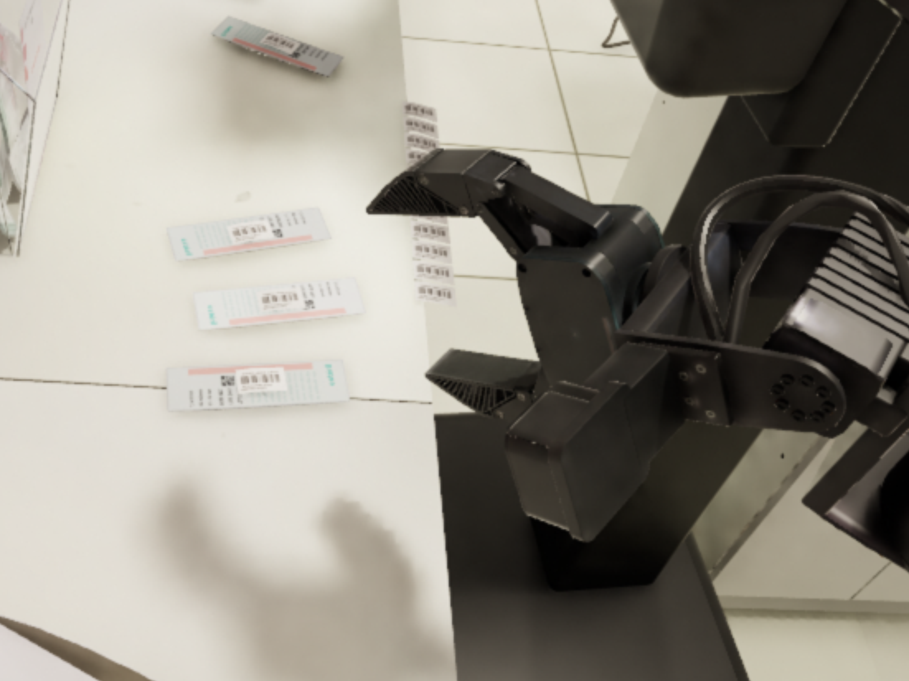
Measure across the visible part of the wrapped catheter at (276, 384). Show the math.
Actual size ~ 12.3 cm
Opposite edges: (166, 390), (346, 381)
Size in pixels = sqrt((346 - 166)**2 + (390 - 381)**2) = 180 px
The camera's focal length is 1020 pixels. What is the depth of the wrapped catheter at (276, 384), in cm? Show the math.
Depth = focal length * actual size / size in pixels = 1020 * 12.3 / 180 = 69.7 cm
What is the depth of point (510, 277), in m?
2.356
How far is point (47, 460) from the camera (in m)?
0.654
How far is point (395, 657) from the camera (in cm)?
59.6
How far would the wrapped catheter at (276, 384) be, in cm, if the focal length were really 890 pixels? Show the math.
Depth = focal length * actual size / size in pixels = 890 * 12.3 / 180 = 60.8 cm
